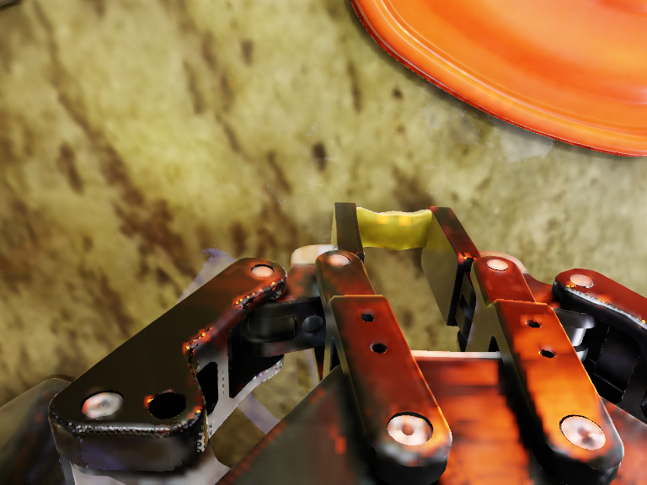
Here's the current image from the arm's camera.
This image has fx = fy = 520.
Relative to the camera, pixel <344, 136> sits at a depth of 7 in.
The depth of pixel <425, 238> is 7 in.
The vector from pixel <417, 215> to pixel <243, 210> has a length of 3 in.
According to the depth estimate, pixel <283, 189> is 8 in from the camera.
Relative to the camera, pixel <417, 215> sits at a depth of 7 in.
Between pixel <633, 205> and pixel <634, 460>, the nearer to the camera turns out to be pixel <634, 460>.
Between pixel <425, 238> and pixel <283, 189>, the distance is 2 in.
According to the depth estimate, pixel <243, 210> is 8 in from the camera.
